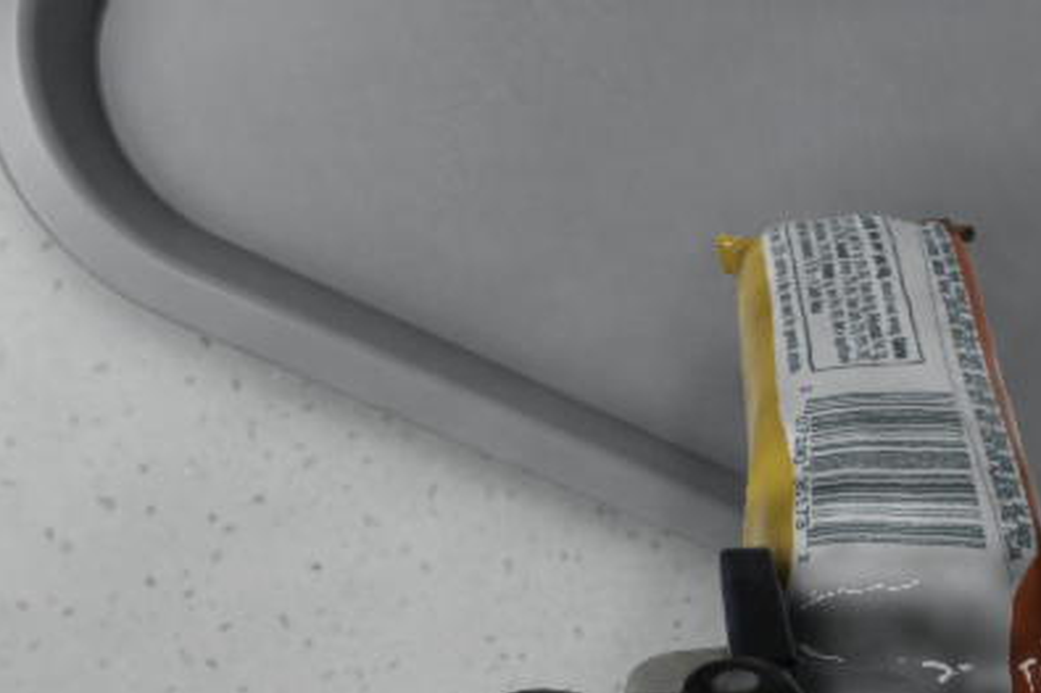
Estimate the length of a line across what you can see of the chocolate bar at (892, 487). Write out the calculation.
Physical size ≈ 4.2 cm
Edges: (743, 526), (1022, 455)
Size in the image = sqrt((1022 - 743)^2 + (526 - 455)^2) = 288 px
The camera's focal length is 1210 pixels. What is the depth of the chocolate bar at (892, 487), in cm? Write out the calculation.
Depth = focal length * physical size / size in the image = 1210 * 4.2 / 288 = 17.6 cm
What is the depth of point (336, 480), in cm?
27.8
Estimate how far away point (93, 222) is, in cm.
23.8
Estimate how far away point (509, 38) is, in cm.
27.3
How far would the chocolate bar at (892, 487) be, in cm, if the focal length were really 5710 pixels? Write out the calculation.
Depth = focal length * physical size / size in the image = 5710 * 4.2 / 288 = 83.3 cm
